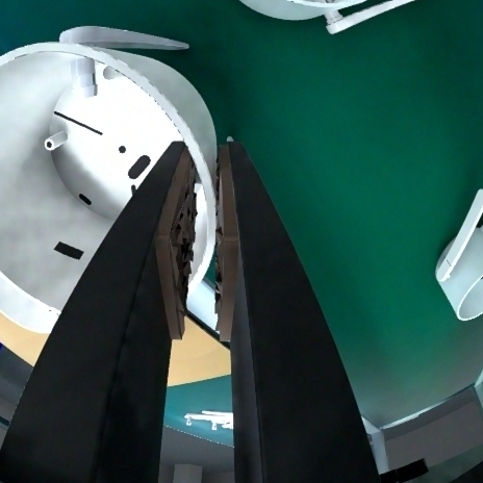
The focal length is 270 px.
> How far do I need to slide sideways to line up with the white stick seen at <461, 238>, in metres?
right 0.229 m
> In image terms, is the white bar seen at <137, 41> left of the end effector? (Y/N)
Y
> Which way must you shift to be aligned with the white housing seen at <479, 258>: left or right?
right
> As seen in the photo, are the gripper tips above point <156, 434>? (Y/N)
Y
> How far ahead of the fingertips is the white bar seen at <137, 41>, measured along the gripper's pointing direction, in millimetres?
41 mm
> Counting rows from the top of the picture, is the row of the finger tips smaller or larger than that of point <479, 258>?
smaller
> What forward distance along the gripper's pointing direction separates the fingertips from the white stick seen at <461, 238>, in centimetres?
7.2 cm
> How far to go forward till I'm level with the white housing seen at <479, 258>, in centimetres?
5.5 cm
